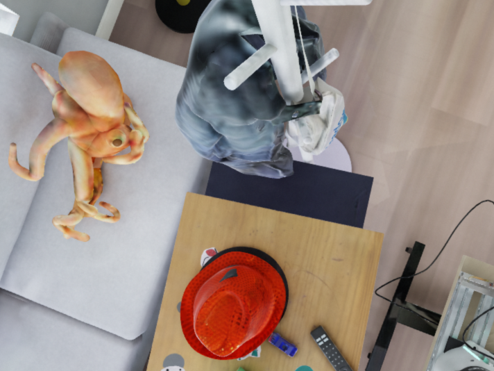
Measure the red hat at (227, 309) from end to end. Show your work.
Real size ≈ 26.1 cm
Edge pixels: (191, 346), (271, 266)
Size in the image = √((271 − 191)² + (346 − 266)²) = 113 px
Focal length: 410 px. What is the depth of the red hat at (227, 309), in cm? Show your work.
Distance from the camera = focal length × real size / size in the image = 410 × 26.1 / 113 = 94.7 cm
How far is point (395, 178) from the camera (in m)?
1.947
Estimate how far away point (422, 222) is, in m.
1.929
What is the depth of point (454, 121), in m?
1.947
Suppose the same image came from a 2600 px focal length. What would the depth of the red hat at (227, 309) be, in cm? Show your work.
Distance from the camera = focal length × real size / size in the image = 2600 × 26.1 / 113 = 600.5 cm
